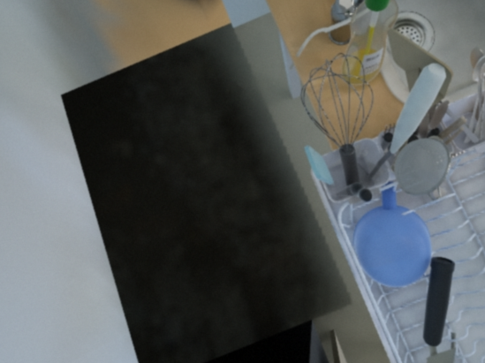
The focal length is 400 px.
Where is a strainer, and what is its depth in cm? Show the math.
Position in the image: (428, 168)
Opposite edges: (412, 195), (431, 137)
Apparent size = sqrt((431 - 412)^2 + (195 - 137)^2) = 61 px
Actual size: about 7.9 cm
Depth = focal length * actual size / apparent size = 400 * 7.9 / 61 = 51.8 cm
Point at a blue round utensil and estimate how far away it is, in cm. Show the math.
Position in the image: (376, 240)
Opposite edges: (365, 213), (420, 277)
Apparent size = sqrt((420 - 365)^2 + (277 - 213)^2) = 84 px
Actual size: about 12.4 cm
Depth = focal length * actual size / apparent size = 400 * 12.4 / 84 = 59.0 cm
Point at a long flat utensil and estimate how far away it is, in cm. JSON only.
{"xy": [423, 94], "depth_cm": 44.8}
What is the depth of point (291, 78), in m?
1.482
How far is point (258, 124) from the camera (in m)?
1.692
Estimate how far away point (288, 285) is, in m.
1.553
